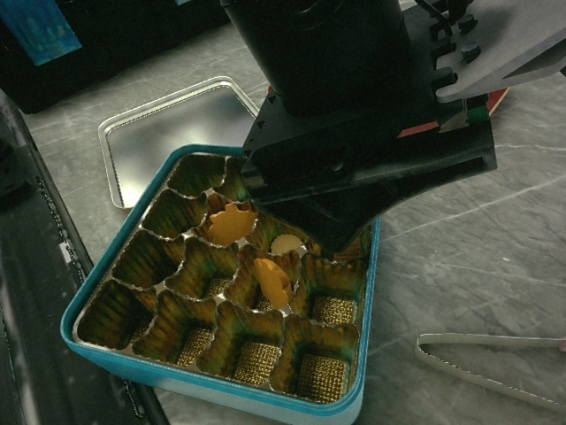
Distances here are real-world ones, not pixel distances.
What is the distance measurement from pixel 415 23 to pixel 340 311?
0.183 metres

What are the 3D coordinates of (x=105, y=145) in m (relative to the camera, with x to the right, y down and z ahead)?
(-0.221, -0.083, 0.427)

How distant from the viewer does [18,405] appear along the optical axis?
0.241 meters

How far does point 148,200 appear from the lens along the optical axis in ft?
0.929

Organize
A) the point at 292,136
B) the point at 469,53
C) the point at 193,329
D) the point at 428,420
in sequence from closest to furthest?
the point at 469,53
the point at 292,136
the point at 428,420
the point at 193,329

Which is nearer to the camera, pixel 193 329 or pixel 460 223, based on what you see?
pixel 193 329

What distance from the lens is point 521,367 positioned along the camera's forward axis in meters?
0.210

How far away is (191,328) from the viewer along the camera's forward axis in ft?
0.837

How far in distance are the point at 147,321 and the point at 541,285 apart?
0.289 m

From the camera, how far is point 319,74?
0.390 ft

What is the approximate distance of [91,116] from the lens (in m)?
0.489

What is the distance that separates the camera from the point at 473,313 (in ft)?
0.771

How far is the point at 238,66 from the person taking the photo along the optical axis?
0.517m

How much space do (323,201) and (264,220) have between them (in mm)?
107

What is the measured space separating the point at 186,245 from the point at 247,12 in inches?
6.85

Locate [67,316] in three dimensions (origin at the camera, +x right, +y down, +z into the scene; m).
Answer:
(-0.135, 0.065, 0.215)

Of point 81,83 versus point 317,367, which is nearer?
point 317,367
